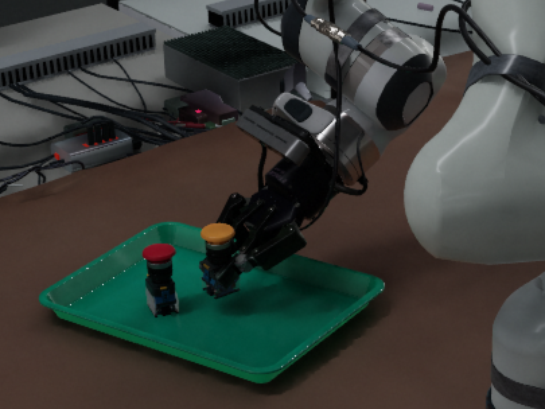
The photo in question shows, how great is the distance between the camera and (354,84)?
1.806 m

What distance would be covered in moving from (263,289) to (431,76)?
0.324m

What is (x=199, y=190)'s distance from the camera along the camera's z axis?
7.232 ft

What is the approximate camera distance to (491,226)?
1266mm

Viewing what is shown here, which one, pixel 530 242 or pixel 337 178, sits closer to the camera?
pixel 530 242

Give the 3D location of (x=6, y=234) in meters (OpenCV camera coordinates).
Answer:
(-0.344, 0.039, 2.098)

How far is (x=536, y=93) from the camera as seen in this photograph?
125.5 cm

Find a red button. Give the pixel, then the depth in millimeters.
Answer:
(162,279), 1862 millimeters

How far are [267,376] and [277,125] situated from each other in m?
0.291

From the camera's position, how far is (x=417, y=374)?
1747 mm

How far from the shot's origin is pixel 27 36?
2.855m

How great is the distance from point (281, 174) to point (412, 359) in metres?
0.262

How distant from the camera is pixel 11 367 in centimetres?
178.7

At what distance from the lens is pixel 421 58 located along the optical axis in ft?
5.916

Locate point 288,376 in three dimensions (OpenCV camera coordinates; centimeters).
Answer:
(1.7, 18.4, 175.2)

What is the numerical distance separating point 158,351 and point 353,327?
0.222 m

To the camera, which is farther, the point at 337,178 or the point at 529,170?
the point at 337,178
